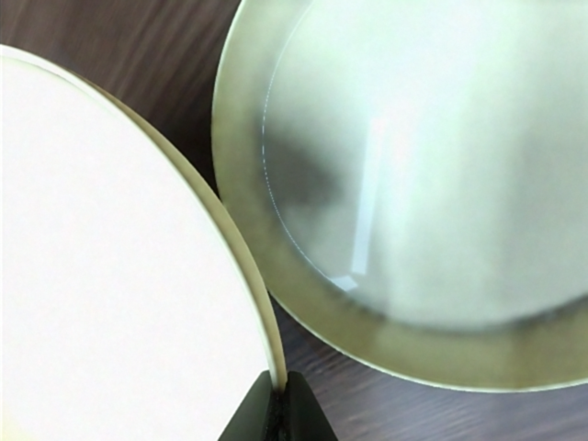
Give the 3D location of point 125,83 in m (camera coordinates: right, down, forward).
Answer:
(-0.102, -0.083, 0.203)

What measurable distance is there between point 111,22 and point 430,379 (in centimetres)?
24.7

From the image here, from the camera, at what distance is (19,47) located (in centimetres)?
23.2

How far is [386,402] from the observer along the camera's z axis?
184mm

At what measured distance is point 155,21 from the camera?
7.29 inches

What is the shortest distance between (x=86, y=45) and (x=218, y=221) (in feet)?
0.681

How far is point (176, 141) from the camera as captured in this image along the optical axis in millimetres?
198

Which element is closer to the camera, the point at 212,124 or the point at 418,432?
the point at 212,124

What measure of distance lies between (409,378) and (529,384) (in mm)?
39

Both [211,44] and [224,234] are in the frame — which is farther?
[211,44]

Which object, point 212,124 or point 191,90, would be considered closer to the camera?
point 212,124

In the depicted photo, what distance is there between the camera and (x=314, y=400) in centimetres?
7.0

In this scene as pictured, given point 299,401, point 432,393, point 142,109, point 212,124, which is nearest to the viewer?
point 299,401

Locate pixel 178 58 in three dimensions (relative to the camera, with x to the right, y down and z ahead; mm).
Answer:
(-63, -89, 185)

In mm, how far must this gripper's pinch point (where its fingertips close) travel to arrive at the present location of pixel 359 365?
109

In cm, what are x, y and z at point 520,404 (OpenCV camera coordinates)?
(10.5, 8.6, 15.6)

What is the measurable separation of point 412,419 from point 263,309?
0.507ft

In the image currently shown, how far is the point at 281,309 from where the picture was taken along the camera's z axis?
197 millimetres

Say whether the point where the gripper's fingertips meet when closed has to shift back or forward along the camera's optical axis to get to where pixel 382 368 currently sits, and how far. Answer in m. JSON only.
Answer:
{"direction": "forward", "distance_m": 0.043}

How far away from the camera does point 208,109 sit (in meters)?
0.185

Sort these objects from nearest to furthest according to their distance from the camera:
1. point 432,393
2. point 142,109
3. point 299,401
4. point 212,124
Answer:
point 299,401
point 212,124
point 432,393
point 142,109

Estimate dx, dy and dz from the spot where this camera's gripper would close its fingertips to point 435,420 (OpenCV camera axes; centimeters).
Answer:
(7.6, 5.9, 8.6)

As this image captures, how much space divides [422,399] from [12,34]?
0.346 m

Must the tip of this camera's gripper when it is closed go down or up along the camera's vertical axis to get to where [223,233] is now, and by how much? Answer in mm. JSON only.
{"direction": "up", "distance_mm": 42}

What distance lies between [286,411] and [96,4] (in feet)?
0.787

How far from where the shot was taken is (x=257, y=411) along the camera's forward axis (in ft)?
0.214

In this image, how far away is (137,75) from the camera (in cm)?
19.8
